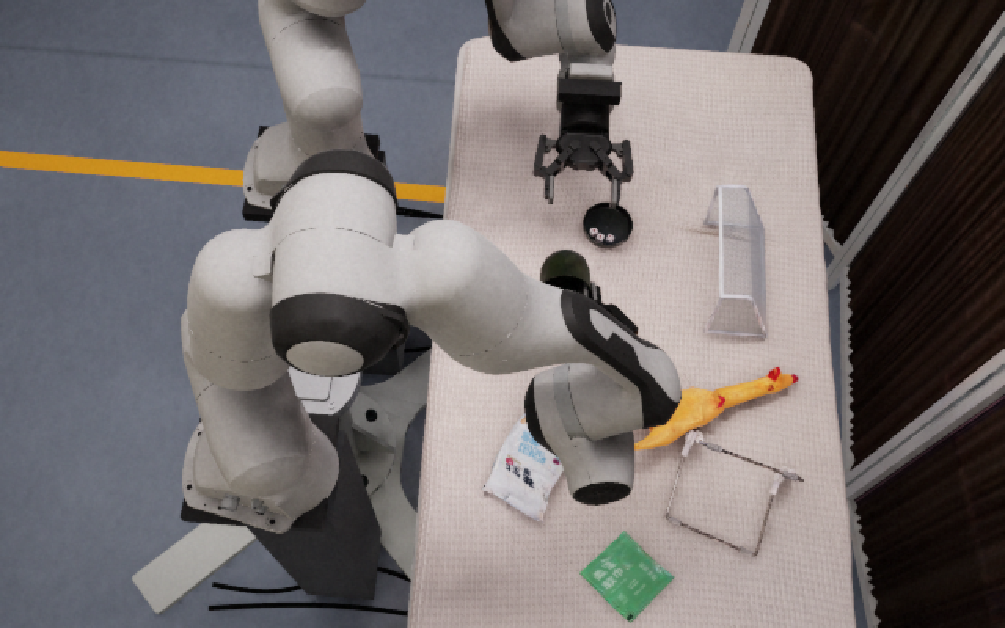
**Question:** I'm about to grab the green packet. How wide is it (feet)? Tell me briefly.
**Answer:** Somewhere near 0.3 feet.

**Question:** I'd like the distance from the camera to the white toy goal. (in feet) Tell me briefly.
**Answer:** Roughly 5.1 feet from the viewpoint.

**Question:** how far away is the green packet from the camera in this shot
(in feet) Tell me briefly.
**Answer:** That's 4.8 feet.

